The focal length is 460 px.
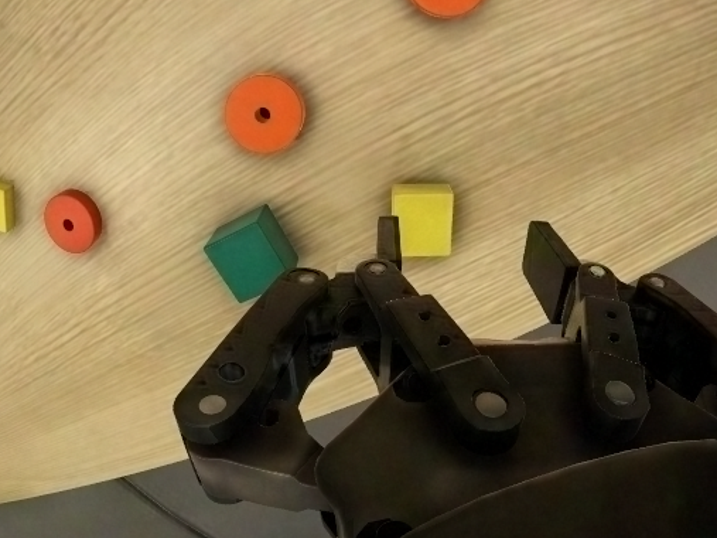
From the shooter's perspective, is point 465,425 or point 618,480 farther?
point 465,425

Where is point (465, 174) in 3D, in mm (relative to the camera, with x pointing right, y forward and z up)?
(52, 218, 46)

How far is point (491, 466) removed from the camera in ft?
0.225

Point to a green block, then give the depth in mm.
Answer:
(248, 269), 217 mm

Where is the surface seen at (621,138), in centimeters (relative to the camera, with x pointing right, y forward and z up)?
(13.5, 20.4, 6.7)

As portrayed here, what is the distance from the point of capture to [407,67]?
19.3 centimetres

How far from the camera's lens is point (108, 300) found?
258 millimetres

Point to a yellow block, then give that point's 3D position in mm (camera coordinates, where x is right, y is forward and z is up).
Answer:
[409,201], at (23, 209, 31)

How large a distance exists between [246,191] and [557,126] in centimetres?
15.7

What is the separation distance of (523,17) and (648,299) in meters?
0.140

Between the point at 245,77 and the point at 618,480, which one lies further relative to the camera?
the point at 245,77

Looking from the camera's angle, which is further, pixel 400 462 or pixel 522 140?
pixel 522 140

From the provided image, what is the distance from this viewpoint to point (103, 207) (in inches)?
8.99

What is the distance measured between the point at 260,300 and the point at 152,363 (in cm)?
21.4

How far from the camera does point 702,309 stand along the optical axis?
0.332 ft

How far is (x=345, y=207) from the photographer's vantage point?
0.746 feet

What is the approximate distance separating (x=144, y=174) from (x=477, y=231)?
175mm

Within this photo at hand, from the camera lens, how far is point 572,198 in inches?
8.73

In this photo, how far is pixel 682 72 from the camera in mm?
185

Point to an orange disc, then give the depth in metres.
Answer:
(239,118), 0.196 metres
